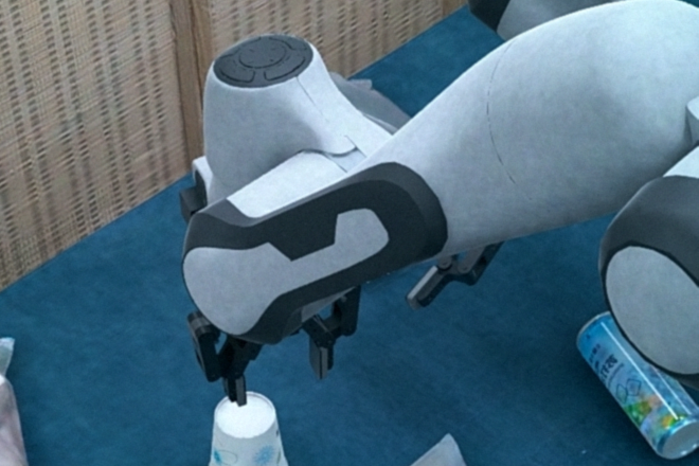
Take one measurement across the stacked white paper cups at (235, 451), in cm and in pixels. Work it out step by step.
True size ≈ 6.4 cm
Endpoints: (210, 458), (281, 441)
Size in the image = √((281 − 210)² + (458 − 441)²) = 73 px
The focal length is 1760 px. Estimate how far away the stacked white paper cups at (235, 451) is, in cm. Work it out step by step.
Distance from the camera = focal length × true size / size in the image = 1760 × 6.4 / 73 = 154.3 cm
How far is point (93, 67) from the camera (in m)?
2.196
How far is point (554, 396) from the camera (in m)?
1.657
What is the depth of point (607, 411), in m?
1.643
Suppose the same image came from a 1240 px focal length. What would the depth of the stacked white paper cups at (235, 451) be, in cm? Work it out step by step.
Distance from the camera = focal length × true size / size in the image = 1240 × 6.4 / 73 = 108.7 cm
